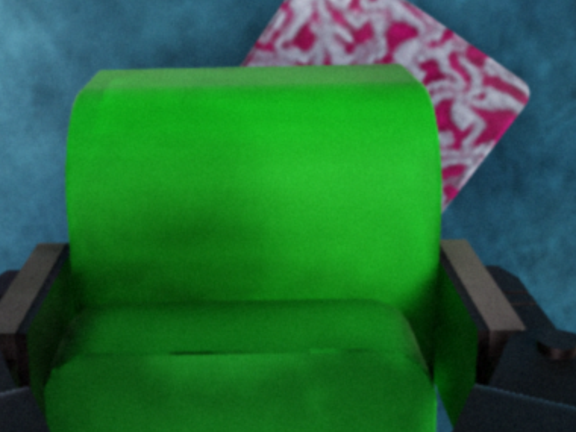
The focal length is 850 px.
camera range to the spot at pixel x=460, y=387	130 mm
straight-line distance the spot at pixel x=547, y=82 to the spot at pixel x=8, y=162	123 mm
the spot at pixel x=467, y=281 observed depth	134 mm
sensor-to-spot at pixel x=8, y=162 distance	189 mm
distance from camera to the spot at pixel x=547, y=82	189 mm
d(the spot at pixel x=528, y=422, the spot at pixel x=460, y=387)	43 mm
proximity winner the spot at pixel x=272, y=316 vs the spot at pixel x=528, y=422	the spot at pixel x=528, y=422
